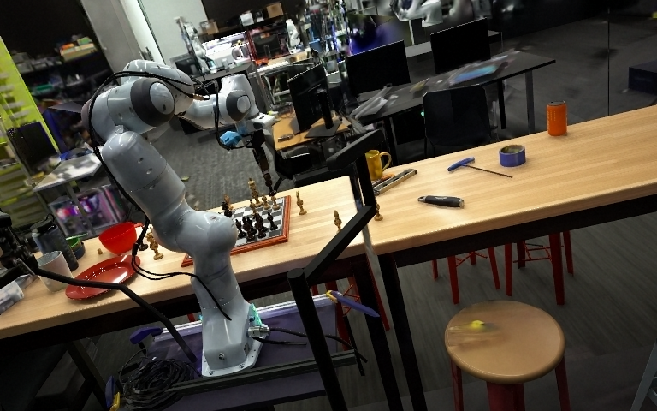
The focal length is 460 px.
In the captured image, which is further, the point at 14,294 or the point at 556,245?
the point at 556,245

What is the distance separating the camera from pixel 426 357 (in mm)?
2256

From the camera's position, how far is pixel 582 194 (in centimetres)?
135.2

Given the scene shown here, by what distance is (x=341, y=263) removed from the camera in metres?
1.465

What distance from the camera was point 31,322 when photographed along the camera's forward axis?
1486 millimetres

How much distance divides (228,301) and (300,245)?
37.9 centimetres

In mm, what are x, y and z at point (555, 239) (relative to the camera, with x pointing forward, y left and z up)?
(2213, -1097, -163)

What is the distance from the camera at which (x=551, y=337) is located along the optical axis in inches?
51.25

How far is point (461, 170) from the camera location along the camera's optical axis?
5.617 feet

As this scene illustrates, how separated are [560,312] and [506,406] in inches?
48.59

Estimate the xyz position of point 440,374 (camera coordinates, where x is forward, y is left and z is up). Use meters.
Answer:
(2.141, -0.522, -0.790)

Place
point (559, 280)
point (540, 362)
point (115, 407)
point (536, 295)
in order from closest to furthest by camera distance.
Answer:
point (115, 407)
point (540, 362)
point (559, 280)
point (536, 295)

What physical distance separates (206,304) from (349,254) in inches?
18.44

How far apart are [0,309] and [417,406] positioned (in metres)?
1.510

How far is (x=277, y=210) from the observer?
1.755 m

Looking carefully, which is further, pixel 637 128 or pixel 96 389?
pixel 96 389

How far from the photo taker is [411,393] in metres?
1.663
